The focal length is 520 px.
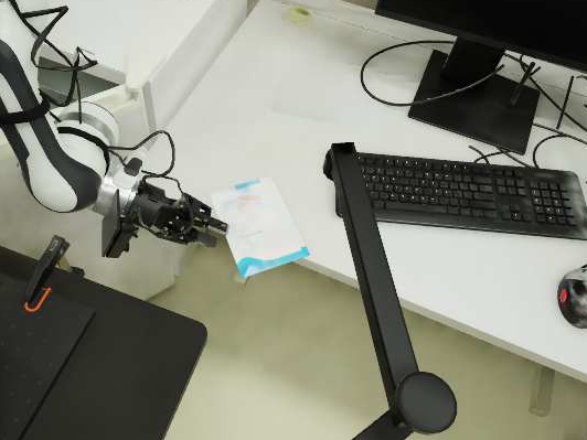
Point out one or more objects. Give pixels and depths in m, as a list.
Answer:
- black keyboard (563, 207): 1.050 m

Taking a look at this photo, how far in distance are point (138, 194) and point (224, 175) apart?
0.22m

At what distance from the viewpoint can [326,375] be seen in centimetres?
156.5

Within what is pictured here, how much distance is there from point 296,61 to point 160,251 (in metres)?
0.63

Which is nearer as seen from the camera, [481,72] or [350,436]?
[481,72]

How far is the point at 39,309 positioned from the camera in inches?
27.65

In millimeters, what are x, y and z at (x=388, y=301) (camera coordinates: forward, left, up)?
(375, -66, -57)

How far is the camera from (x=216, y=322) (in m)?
1.61

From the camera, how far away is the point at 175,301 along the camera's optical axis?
163.3 cm

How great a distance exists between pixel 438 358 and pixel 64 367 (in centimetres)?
123.5

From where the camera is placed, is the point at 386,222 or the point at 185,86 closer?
the point at 386,222

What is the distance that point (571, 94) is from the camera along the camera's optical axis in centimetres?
125.1

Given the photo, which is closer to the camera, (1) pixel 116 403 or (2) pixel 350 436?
(1) pixel 116 403

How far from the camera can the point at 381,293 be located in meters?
0.38

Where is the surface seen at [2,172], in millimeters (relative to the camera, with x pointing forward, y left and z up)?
(899, 522, 85)

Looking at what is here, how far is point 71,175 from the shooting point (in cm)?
67.3

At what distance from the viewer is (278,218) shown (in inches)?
38.23

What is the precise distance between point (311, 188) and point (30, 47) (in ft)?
1.87
